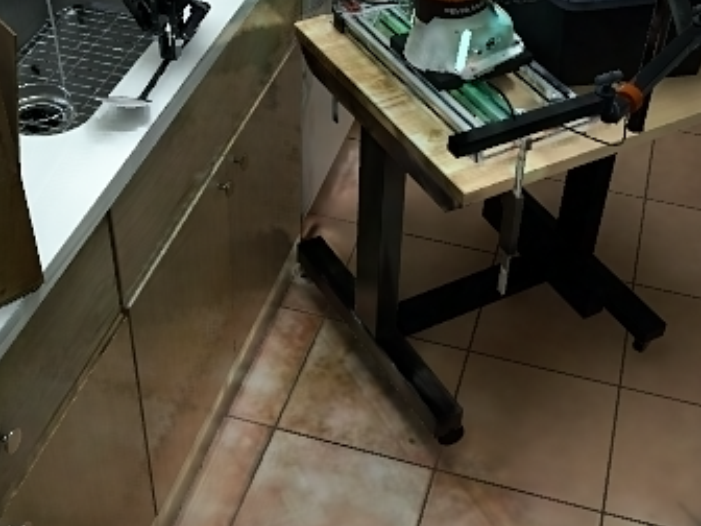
**Question:** How far is the spoon seen at (x=119, y=103) from where the picture was taken? No need to be exact. Reply in plain English.
**Answer:** From the viewpoint of this photo, the spoon seen at (x=119, y=103) is 5 ft away.

**Question:** Which sits further from the lens, the spot at pixel (x=697, y=462) or the cabinet door seen at (x=92, y=499)? Reply in plain English.
**Answer:** Ranking the cabinet door seen at (x=92, y=499) and the spot at pixel (x=697, y=462) by depth, the farther comes out as the spot at pixel (x=697, y=462).

**Question:** depth check: the spot at pixel (x=172, y=122) beyond the spot at pixel (x=514, y=449)? (yes/no)
**Answer:** no

**Question:** What depth does the camera see the spot at pixel (x=195, y=339) at? No need to be exact. Reply in plain English.
**Answer:** The estimated depth of the spot at pixel (x=195, y=339) from the camera is 7 ft.

**Question:** What's the 3D distance the spoon seen at (x=119, y=103) to the cabinet door seen at (x=92, y=499)? No need to be exact. Reply in plain English.
**Answer:** distance from the spoon seen at (x=119, y=103) to the cabinet door seen at (x=92, y=499) is roughly 2 ft

